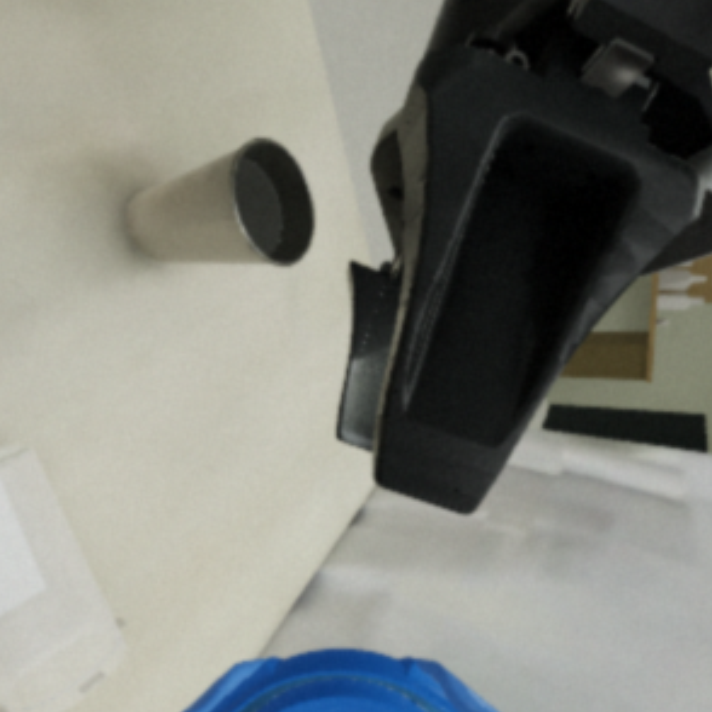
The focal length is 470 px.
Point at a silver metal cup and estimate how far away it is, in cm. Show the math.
Pixel: (257, 221)
Endpoints: (130, 202), (314, 202)
Span in the image = 314 - 130 = 184 px
True span ≈ 15.4 cm
Depth = focal length * true span / span in the image = 470 * 15.4 / 184 = 39.3 cm
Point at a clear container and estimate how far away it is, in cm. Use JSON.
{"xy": [6, 589], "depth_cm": 28.4}
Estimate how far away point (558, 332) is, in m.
0.087
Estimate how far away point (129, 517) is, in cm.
42.1
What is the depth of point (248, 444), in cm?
53.9
